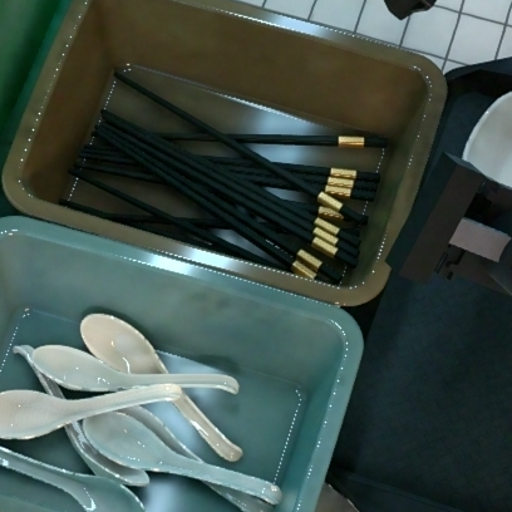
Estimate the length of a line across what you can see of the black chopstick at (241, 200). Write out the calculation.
Physical size ≈ 23.9 cm
Edge pixels: (101, 123), (356, 264)
Size in the image = √((356 − 101)² + (264 − 123)²) = 291 px
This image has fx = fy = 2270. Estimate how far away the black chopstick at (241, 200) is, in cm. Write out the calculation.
Depth = focal length × physical size ÷ size in the image = 2270 × 23.9 ÷ 291 = 186.4 cm
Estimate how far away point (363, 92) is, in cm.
182.2
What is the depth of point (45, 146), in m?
1.770
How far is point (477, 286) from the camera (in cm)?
180.1
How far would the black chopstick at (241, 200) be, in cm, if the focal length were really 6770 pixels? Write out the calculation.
Depth = focal length × physical size ÷ size in the image = 6770 × 23.9 ÷ 291 = 556.0 cm
